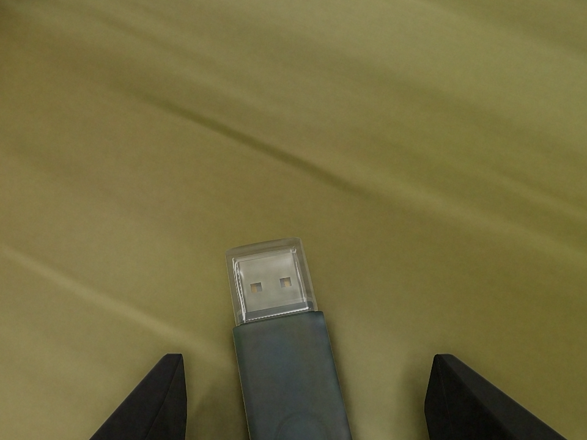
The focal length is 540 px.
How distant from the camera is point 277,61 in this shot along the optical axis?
0.453 feet

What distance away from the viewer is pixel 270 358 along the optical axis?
0.335ft

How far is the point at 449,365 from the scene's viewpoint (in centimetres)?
8.9

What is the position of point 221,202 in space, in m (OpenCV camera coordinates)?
(-0.017, -0.004, 0.123)

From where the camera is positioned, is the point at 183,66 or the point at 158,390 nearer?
the point at 158,390

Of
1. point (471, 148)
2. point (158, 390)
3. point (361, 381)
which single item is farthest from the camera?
point (471, 148)

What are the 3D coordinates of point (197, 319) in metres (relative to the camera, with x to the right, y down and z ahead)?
(-0.020, 0.021, 0.113)

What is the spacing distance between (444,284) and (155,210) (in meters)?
0.066

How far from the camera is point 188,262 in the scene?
117mm

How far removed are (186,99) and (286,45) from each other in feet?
0.100

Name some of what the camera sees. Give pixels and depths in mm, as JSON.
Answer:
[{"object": "grey usb drive", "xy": [303, 357], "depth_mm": 103}]

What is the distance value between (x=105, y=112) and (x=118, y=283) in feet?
0.145

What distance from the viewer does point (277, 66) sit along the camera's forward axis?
0.451 ft

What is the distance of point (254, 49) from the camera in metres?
0.139

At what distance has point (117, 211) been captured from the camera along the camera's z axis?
0.121 meters

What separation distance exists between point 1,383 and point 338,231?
77mm

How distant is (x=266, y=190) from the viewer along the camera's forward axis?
12.4 cm

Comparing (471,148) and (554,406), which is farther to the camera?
(471,148)
